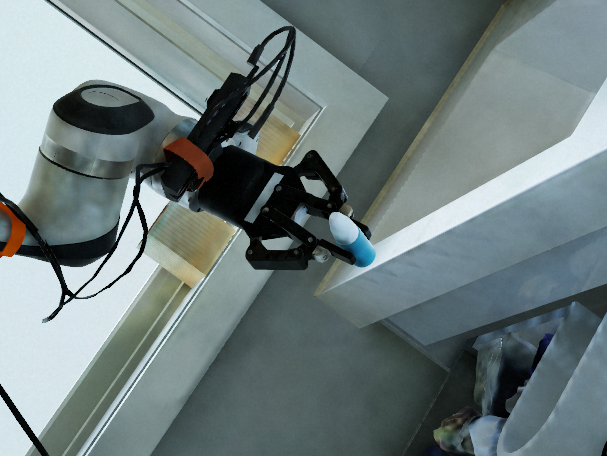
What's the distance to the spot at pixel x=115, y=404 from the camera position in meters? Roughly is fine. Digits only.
1.9
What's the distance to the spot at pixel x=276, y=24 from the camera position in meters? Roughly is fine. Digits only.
2.0
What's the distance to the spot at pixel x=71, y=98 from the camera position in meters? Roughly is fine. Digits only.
1.5
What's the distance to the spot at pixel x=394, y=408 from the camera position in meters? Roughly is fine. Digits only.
1.9
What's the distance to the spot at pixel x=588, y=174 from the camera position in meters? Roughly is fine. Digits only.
1.3
